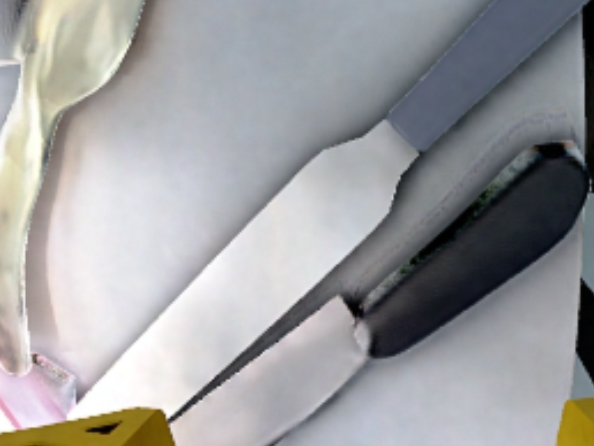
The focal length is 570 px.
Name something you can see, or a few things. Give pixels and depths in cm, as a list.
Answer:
- long metal spatula (355,194): 23.2 cm

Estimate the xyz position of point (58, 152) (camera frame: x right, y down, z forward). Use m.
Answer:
(-0.124, -0.033, 0.274)

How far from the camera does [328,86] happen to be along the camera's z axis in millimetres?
234

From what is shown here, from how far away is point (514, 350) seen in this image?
23.8 centimetres

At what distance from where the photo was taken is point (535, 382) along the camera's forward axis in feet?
0.784

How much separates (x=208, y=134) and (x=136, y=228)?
0.198 feet

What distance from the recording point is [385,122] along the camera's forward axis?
222mm

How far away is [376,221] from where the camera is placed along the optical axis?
0.232m

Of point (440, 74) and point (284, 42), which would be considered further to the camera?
point (284, 42)

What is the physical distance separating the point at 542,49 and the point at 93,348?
0.878 ft

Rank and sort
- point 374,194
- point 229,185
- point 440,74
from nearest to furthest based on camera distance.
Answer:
1. point 440,74
2. point 374,194
3. point 229,185

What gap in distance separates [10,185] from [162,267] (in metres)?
0.086

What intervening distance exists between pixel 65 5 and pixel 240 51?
86 millimetres

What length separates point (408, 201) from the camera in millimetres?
236

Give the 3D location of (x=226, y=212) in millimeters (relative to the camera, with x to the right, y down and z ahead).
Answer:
(-32, -4, 257)

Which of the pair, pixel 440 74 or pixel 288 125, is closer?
pixel 440 74

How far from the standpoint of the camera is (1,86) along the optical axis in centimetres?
27.7

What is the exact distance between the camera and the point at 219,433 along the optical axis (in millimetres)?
278
